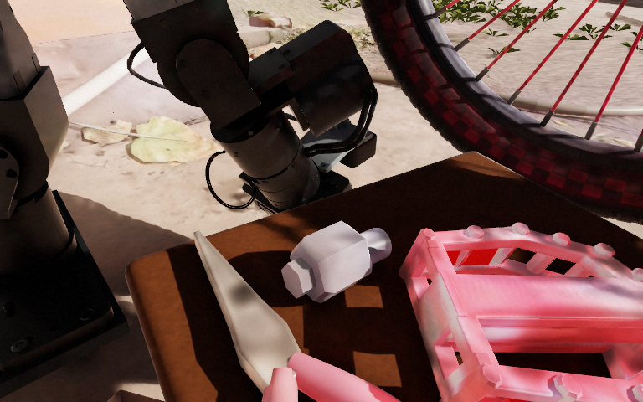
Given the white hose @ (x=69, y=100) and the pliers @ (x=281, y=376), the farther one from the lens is the white hose.
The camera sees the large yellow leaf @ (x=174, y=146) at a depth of 69.6 cm.
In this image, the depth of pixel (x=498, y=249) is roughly 15.9 cm.
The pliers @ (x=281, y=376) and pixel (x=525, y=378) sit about 6.5 cm from each other.
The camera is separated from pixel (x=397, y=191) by 21.5 cm.
